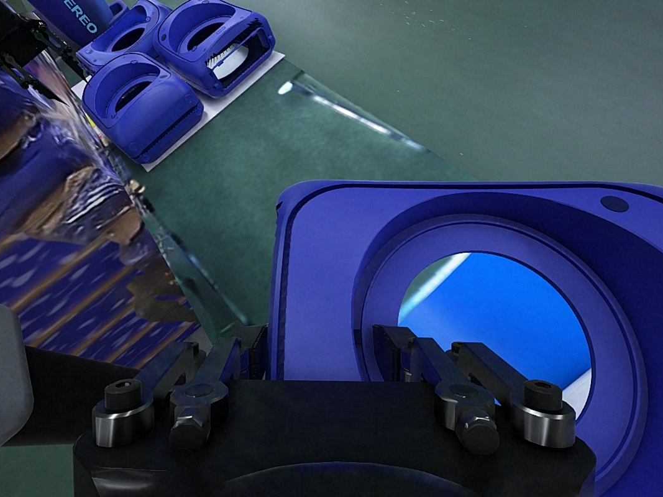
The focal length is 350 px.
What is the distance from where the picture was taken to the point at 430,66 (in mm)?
598

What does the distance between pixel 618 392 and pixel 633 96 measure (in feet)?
1.60

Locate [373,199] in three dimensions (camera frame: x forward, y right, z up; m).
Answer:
(0.171, 0.020, 0.024)

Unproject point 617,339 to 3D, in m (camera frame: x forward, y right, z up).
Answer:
(0.171, 0.133, -0.043)

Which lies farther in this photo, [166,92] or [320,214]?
[166,92]

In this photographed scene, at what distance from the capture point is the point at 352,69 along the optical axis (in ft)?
2.13

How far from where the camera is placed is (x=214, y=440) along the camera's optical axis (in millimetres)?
62

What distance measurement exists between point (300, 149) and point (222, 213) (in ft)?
0.53

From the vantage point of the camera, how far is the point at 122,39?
82.8cm

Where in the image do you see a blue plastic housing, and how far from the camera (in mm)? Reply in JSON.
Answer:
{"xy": [186, 33], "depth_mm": 712}

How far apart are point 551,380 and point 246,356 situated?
1.101 feet

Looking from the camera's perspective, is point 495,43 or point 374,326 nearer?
point 374,326

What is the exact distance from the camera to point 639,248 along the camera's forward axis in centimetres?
16.2

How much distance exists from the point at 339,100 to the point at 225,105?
231 mm

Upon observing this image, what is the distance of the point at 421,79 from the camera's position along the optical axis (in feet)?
1.93

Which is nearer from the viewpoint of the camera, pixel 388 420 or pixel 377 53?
pixel 388 420

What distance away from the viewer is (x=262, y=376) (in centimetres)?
13.9

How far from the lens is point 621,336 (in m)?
0.17
